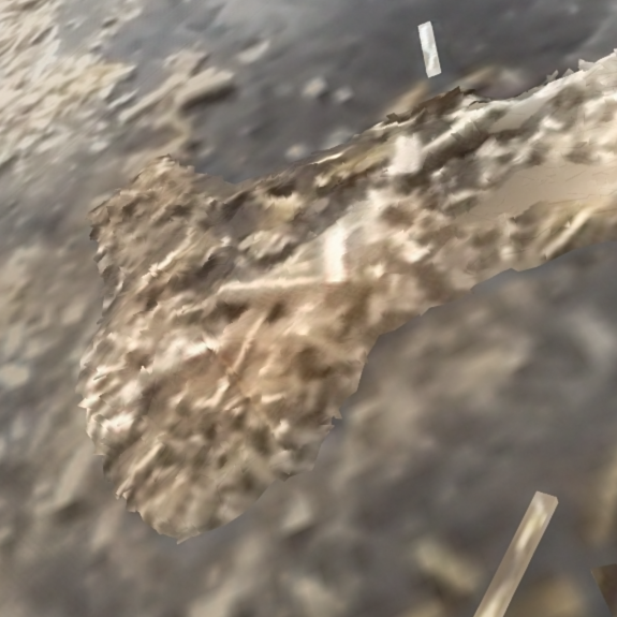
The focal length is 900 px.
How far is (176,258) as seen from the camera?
232 millimetres

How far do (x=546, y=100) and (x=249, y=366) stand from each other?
9.8 cm

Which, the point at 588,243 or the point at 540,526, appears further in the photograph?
the point at 588,243

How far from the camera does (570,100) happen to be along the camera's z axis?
0.216 metres

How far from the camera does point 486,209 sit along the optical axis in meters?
0.202

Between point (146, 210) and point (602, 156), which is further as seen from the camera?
point (146, 210)

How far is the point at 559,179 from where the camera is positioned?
7.90 inches

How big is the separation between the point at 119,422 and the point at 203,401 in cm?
2.0

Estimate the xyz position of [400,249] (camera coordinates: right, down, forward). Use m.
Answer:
(0.021, -0.013, 0.204)

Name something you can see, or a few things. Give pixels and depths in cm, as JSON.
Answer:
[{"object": "white chip", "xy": [434, 65], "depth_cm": 24.8}]

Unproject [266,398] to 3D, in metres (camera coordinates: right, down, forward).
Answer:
(-0.009, 0.019, 0.191)

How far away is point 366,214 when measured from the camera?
216 millimetres

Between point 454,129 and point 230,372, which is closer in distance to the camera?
point 230,372

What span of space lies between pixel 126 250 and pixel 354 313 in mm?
75

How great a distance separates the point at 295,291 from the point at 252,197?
39 mm

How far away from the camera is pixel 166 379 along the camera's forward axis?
206mm

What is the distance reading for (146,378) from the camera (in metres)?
0.208

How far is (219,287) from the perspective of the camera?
0.219 meters
